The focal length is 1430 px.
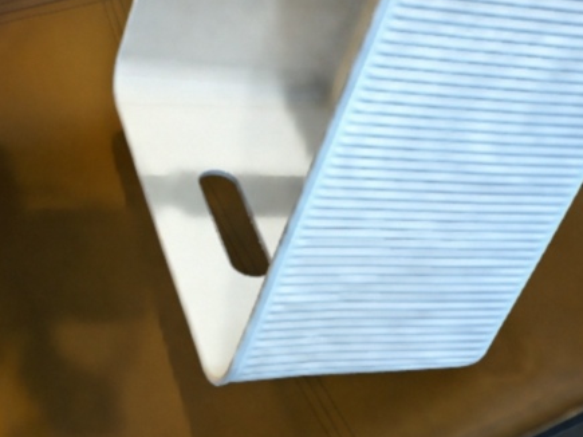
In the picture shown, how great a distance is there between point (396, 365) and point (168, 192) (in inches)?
7.43

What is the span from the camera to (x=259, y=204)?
88.6cm

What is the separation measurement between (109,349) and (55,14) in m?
0.280

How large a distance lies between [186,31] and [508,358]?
29.7 cm

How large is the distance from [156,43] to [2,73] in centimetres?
12.6

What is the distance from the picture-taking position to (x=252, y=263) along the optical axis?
919mm

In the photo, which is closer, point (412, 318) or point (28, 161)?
point (412, 318)

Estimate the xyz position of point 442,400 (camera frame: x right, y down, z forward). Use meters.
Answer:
(0.089, 0.107, 0.843)

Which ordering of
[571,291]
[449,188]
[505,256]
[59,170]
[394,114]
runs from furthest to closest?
[59,170] > [571,291] > [505,256] > [449,188] > [394,114]

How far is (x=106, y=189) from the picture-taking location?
94.9cm

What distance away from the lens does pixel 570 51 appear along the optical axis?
0.663 meters

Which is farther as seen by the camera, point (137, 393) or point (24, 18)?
point (24, 18)

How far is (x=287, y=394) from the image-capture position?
85.3cm

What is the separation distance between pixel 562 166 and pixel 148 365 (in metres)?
0.286

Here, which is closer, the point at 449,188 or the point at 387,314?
the point at 449,188

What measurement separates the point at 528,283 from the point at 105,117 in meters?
0.320

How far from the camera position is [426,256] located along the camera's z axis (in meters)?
0.724

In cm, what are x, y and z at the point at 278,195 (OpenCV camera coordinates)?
(-0.8, -1.5, 89.8)

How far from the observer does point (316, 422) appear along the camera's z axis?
83.9cm

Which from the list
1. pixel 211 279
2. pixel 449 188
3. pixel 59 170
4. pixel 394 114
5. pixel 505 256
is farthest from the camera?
pixel 59 170

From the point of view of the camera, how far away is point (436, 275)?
0.737 m

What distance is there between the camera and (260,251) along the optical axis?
3.032 feet

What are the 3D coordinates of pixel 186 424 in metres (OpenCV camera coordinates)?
(-0.061, 0.120, 0.830)
